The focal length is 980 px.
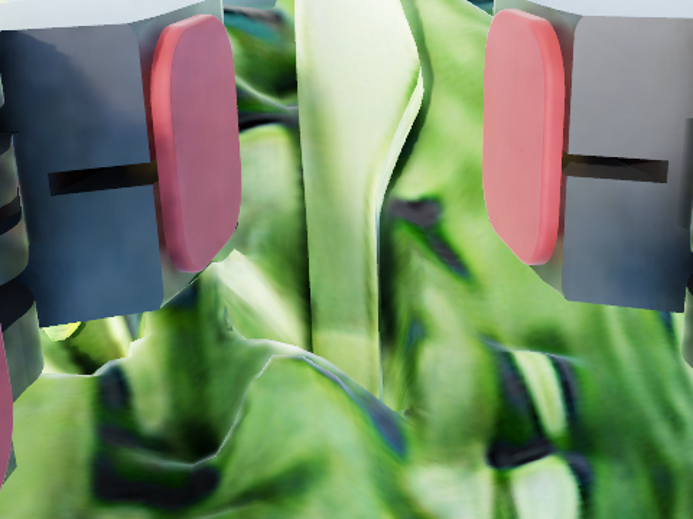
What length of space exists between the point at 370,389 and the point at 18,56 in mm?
94

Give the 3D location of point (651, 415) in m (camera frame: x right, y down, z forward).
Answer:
(0.057, 0.029, 0.179)

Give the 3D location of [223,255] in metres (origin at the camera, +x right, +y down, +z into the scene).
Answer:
(-0.023, -0.001, 0.184)

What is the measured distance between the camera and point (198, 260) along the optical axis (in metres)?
0.137

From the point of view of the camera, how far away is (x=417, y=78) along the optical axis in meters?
0.178

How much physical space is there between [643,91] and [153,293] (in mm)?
68

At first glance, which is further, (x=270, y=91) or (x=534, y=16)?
(x=270, y=91)

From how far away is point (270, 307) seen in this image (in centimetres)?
17.9

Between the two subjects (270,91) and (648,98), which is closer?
(648,98)

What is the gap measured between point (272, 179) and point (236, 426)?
0.055 metres

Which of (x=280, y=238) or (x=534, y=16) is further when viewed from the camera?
(x=280, y=238)

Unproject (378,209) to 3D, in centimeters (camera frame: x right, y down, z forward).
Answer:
(0.6, -0.9, 18.5)

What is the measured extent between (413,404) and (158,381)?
0.148 ft

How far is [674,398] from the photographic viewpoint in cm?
18.3

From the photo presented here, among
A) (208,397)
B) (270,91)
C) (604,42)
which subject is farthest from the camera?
(270,91)

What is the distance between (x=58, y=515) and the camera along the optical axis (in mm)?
146

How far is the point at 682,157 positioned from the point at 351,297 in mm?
79

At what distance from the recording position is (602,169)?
12.8 centimetres

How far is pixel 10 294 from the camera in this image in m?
0.120

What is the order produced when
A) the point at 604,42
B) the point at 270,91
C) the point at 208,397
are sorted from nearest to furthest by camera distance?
the point at 604,42, the point at 208,397, the point at 270,91

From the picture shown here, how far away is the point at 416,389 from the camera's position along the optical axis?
0.579 ft

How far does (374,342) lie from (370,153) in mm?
36

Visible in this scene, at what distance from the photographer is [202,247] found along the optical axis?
0.139m
